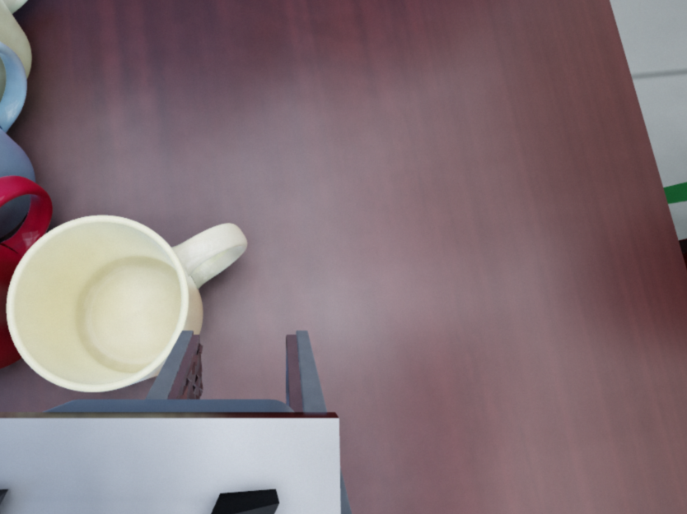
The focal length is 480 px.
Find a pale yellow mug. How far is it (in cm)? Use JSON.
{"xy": [100, 322], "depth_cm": 30.5}
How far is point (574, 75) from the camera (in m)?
0.374
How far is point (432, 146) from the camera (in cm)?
35.4
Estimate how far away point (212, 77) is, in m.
0.349
